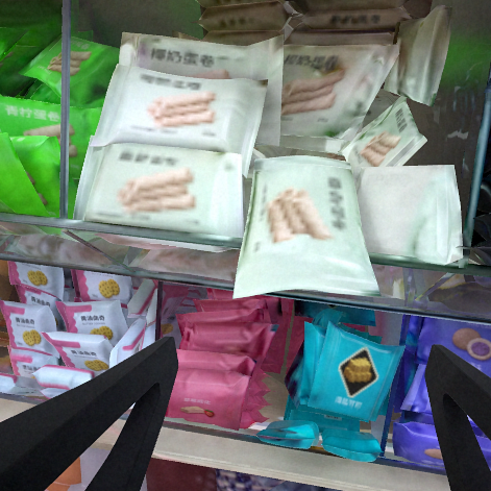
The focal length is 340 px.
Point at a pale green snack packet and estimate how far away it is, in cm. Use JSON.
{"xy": [296, 253], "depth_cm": 14.7}
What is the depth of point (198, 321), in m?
0.308
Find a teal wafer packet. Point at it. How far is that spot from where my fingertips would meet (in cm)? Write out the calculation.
Where the fingertips would meet: pixel (299, 355), depth ≈ 11.5 cm
Teal wafer packet: pixel (340, 389), depth ≈ 26.0 cm
Forward = object depth - fingertip depth = 26.0 - 11.5 = 14.5 cm
Right of the fingertips ≈ 3.2 cm
Down from the fingertips ≈ 7.0 cm
Total distance = sqrt(forward^2 + right^2 + down^2) = sqrt(14.5^2 + 3.2^2 + 7.0^2) = 16.4 cm
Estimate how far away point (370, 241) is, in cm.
17.4
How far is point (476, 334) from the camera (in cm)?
25.9
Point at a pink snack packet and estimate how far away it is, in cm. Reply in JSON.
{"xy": [194, 390], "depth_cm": 27.5}
